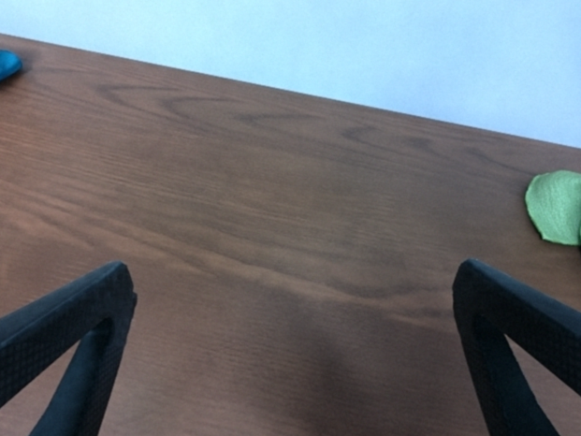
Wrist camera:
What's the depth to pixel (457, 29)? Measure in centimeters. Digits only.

44.3

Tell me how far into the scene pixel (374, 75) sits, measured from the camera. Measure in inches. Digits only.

19.7

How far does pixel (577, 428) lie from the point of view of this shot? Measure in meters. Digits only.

0.239

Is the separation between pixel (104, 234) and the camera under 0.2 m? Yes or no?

no

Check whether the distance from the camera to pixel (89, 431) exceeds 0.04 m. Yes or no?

yes

